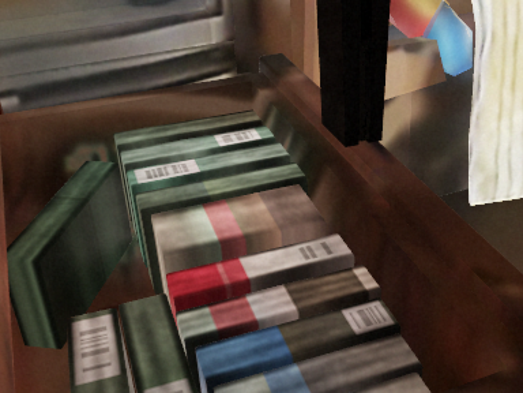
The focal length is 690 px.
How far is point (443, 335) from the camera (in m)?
0.27
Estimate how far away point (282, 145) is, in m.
0.42
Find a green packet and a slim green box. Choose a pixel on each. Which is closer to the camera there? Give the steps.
Green packet: at (150, 369), depth ≈ 25.4 cm
Slim green box: at (64, 254), depth ≈ 33.5 cm
Depths: 25.4 < 33.5
Closer to the camera: green packet
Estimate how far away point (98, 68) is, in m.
1.01
